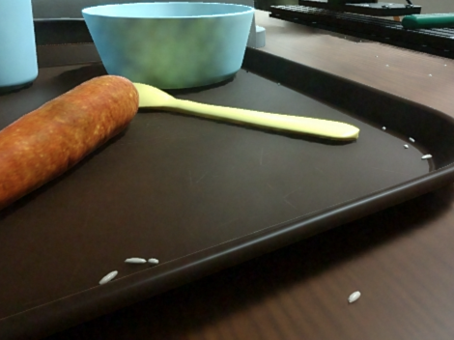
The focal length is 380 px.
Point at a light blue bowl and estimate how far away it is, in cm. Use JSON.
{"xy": [130, 39], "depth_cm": 22.6}
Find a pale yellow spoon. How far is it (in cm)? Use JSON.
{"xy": [157, 99], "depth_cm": 21.5}
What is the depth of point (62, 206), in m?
0.128
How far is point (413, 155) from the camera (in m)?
0.168
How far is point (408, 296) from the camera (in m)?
0.099
